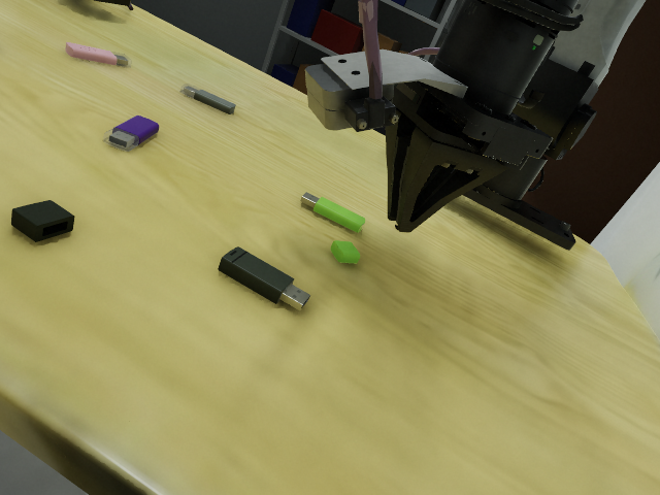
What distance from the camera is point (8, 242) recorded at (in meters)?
0.20

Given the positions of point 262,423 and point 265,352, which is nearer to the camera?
point 262,423

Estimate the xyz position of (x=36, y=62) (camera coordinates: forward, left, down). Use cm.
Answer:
(38.3, 24.4, -15.4)

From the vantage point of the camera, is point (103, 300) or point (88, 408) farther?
point (103, 300)

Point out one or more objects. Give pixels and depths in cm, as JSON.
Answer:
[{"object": "clear usb drive cap", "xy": [117, 140], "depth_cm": 31.1}, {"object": "pink usb drive", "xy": [85, 53], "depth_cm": 42.8}, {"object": "black usb drive cap", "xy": [35, 225], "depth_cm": 20.6}, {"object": "gray usb drive", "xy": [221, 101], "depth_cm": 46.2}, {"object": "green usb drive cap", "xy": [348, 256], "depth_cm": 30.1}, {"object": "purple usb drive", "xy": [136, 125], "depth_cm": 33.7}]

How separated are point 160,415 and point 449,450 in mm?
125

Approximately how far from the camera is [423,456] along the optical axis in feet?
0.64

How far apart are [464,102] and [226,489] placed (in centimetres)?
20.8

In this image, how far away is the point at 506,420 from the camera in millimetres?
235

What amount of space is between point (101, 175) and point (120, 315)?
0.398ft

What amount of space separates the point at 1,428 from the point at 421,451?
16.0 cm

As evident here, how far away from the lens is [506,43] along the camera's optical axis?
0.777 feet

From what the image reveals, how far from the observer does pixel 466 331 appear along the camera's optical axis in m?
0.29

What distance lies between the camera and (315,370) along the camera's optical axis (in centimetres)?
21.2

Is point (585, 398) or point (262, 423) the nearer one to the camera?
point (262, 423)

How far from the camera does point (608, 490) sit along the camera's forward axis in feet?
0.72

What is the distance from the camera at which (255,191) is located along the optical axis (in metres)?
0.34

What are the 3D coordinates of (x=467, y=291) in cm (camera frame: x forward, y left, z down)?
(34.3, -10.6, 3.4)
